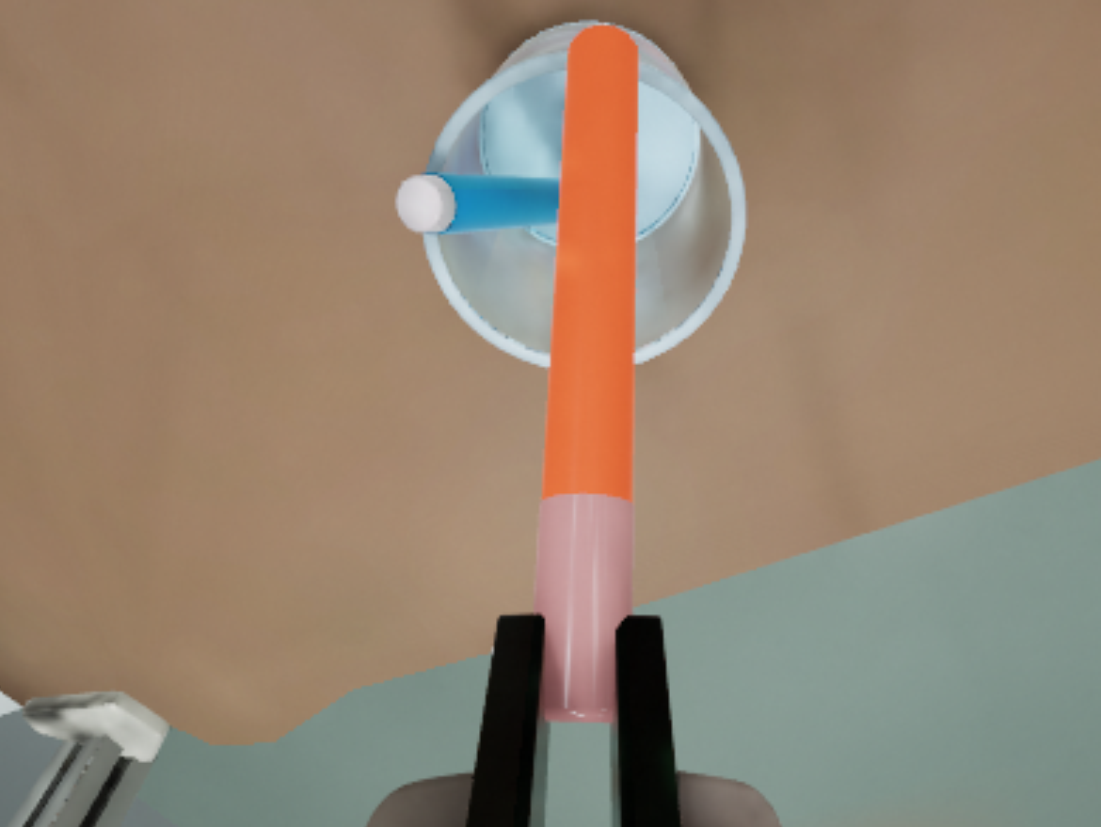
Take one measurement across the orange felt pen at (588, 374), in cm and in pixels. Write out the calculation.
True size: about 1.4 cm
Opposite edges: (550, 372), (634, 377)
Size in the image = sqrt((634 - 550)^2 + (377 - 372)^2) = 84 px
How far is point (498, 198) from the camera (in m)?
0.212
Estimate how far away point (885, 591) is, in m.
1.428
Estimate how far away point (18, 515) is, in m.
0.398
